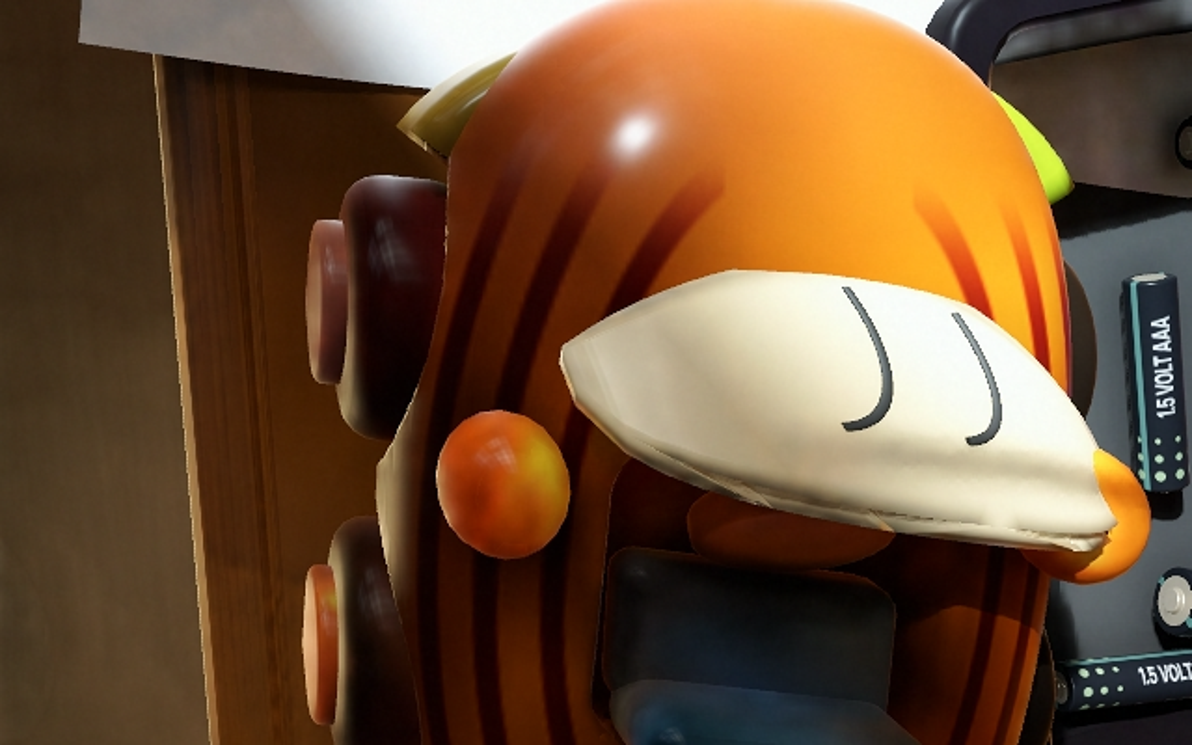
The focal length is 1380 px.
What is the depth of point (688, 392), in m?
0.133
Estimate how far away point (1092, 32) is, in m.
0.251
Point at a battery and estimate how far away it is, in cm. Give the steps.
Pixel: (1161, 356)
Edges: (1148, 273), (1164, 491)
Size in the image = sqrt((1164 - 1148)^2 + (491 - 273)^2) = 219 px
Physical size ≈ 4.4 cm
Distance from the camera = focal length * physical size / size in the image = 1380 * 4.4 / 219 = 27.7 cm
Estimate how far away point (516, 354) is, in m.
0.143
